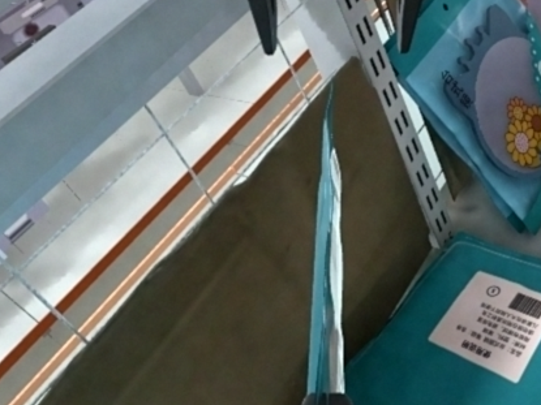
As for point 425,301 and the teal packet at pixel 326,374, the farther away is point 425,301.
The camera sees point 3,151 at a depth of 288 mm.
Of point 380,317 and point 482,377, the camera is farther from point 380,317.
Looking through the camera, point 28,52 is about 339 mm away.
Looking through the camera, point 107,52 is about 308 mm away.
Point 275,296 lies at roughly 449 mm from the camera.
